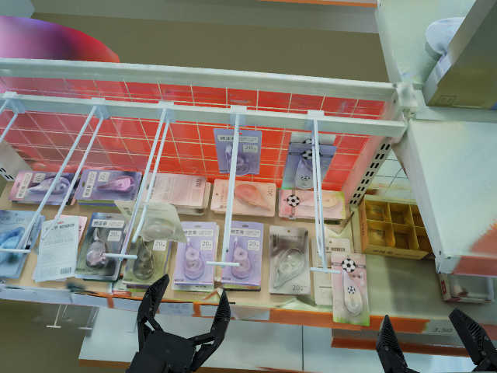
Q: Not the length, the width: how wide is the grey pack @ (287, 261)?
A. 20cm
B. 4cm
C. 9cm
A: C
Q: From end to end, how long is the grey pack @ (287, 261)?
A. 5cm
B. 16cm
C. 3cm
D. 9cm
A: B
